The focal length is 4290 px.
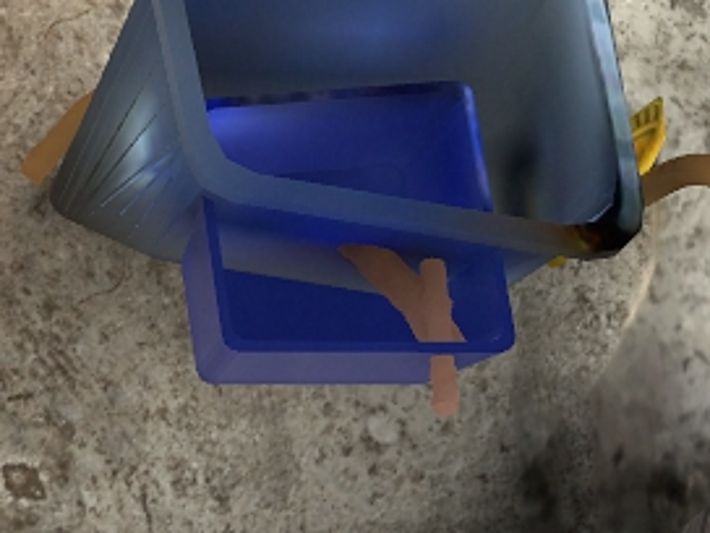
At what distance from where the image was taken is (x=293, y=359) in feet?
12.401

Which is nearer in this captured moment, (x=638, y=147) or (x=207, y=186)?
(x=207, y=186)

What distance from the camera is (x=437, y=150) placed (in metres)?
3.923

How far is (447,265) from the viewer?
387.0 cm

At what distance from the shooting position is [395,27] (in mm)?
3896

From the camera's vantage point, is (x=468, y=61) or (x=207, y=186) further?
(x=468, y=61)

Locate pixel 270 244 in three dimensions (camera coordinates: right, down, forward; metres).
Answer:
(-0.076, -0.020, 3.855)

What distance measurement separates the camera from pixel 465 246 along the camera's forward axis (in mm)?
3818

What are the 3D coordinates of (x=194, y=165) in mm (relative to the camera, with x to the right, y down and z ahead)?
(-139, -87, 3701)

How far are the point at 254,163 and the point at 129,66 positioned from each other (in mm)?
184

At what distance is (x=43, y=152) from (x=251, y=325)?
24.7 cm

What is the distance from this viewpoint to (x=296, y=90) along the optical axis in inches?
154.33

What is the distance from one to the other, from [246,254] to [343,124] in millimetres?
147

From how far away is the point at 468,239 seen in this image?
3.753m

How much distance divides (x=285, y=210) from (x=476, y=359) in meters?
0.236

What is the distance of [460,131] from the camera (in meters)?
3.869
